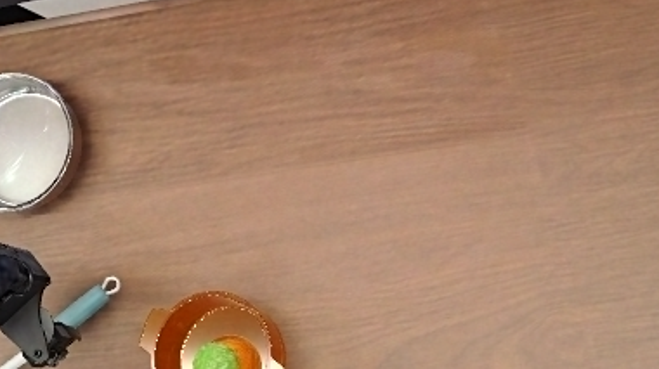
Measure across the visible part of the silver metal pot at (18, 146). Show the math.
Actual size ≈ 9.4 cm
Edge pixels: (20, 73), (20, 209)
Size in pixels = 209 - 73 = 136 px
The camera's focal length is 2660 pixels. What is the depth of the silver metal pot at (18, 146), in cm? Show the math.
Distance from the camera = focal length * actual size / size in pixels = 2660 * 9.4 / 136 = 183.9 cm
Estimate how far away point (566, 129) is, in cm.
172.7
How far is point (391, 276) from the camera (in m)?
1.75
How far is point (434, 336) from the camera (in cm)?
172.8
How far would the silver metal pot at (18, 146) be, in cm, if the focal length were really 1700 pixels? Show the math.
Distance from the camera = focal length * actual size / size in pixels = 1700 * 9.4 / 136 = 117.5 cm
